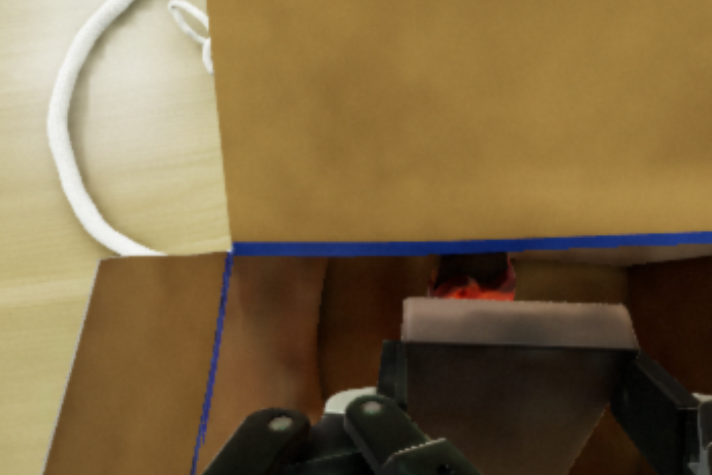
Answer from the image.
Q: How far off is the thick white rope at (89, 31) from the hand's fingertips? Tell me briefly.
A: Close to 0.438 metres.
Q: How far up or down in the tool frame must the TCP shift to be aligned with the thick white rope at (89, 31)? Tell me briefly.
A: It's 0.156 metres up in the gripper's frame.
